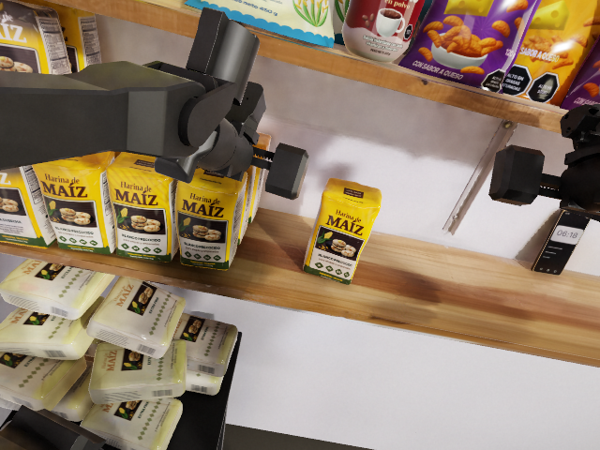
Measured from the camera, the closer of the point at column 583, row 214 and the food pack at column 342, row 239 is the point at column 583, row 214.
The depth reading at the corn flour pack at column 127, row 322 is 645 mm.
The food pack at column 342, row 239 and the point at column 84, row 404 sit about 620 mm from each other.
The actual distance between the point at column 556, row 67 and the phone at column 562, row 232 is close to 513 mm.
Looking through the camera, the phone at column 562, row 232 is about 801 mm away.
